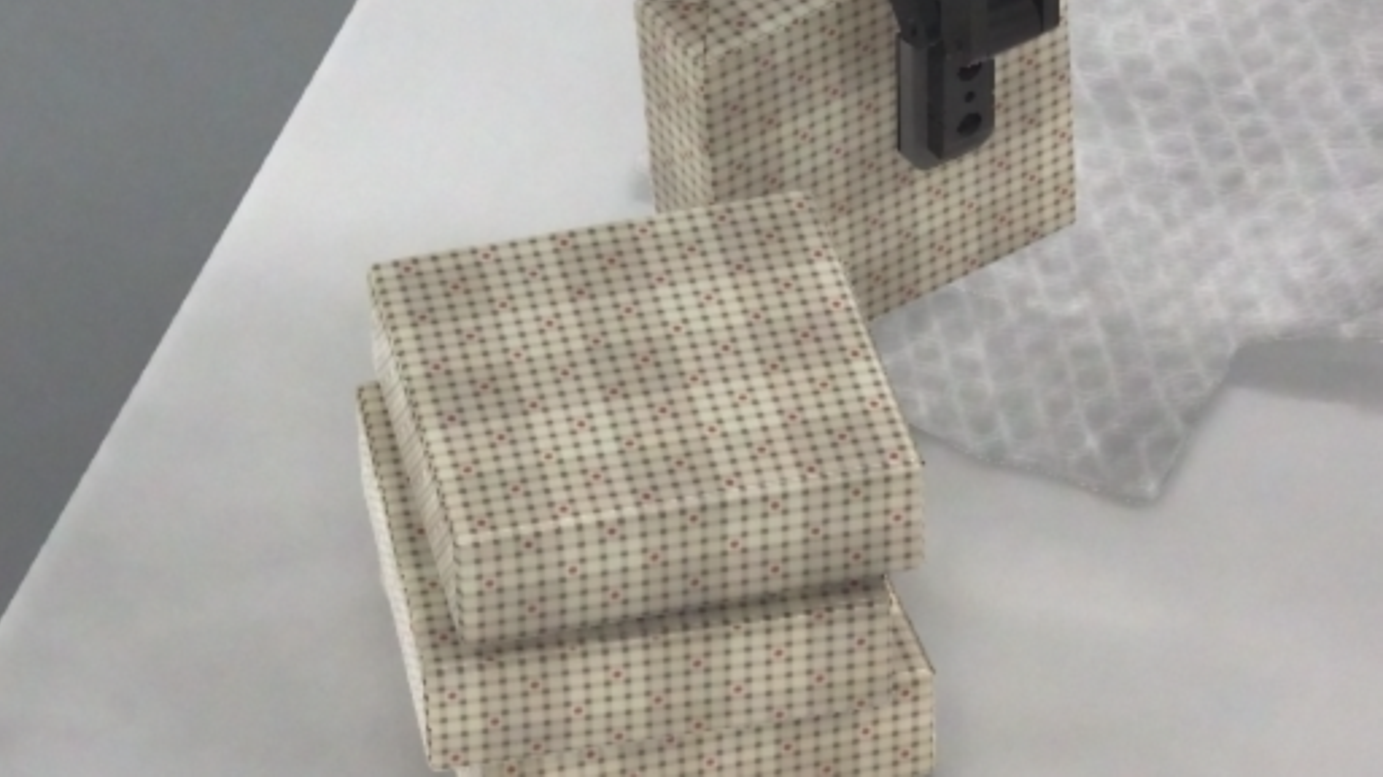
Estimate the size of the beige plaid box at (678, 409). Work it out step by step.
True size: about 10.7 cm
Opposite edges: (404, 458), (886, 373)
Size in pixels = sqrt((886 - 404)^2 + (458 - 373)^2) = 489 px
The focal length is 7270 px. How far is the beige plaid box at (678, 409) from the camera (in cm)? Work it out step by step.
Distance from the camera = focal length * true size / size in pixels = 7270 * 10.7 / 489 = 159.1 cm
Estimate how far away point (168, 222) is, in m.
3.05
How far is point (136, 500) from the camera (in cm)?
171.4
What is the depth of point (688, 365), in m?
1.59
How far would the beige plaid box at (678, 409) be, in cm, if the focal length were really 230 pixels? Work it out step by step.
Distance from the camera = focal length * true size / size in pixels = 230 * 10.7 / 489 = 5.0 cm
